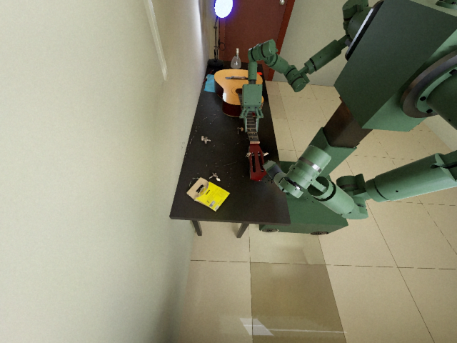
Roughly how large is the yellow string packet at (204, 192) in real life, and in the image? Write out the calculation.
True span ≈ 15.4 cm
Edges: (192, 185), (222, 202)
Span in pixels = √((222 − 192)² + (202 − 185)²) = 34 px
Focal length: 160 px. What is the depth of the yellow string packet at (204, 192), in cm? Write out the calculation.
Depth = focal length × true span / span in pixels = 160 × 15.4 / 34 = 72.5 cm
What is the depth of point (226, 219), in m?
0.651
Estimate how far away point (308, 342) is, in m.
0.992
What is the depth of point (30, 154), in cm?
17.4
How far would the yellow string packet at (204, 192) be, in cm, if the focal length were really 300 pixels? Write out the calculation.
Depth = focal length × true span / span in pixels = 300 × 15.4 / 34 = 135.9 cm
